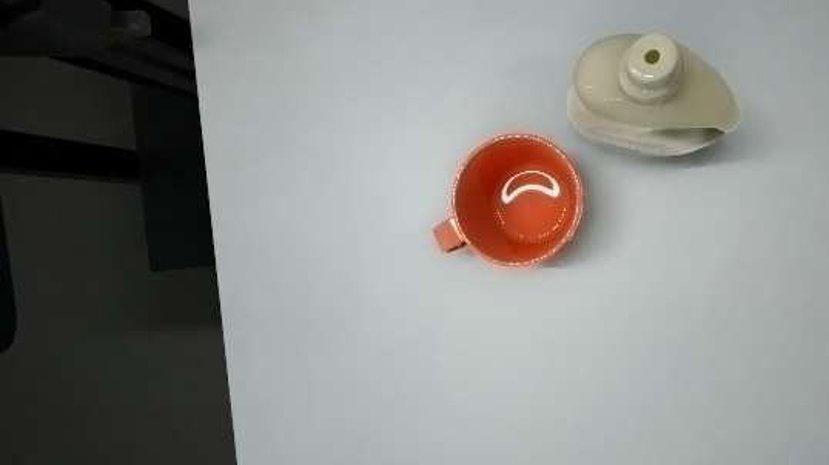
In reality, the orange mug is 5.8 cm wide.
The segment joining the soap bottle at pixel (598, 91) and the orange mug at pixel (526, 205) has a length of 9.0 cm.
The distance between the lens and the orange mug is 22.1 cm.
